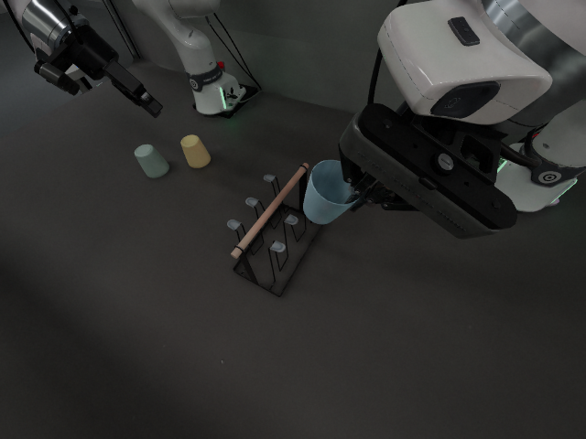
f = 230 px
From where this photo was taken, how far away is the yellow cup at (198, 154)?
0.735m
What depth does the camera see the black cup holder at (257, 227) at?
0.421m
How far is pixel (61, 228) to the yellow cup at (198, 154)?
0.430m
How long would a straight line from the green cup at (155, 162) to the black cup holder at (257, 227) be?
0.506m
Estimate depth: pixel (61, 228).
0.661m
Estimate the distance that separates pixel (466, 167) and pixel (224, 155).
0.763m
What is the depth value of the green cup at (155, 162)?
0.720m
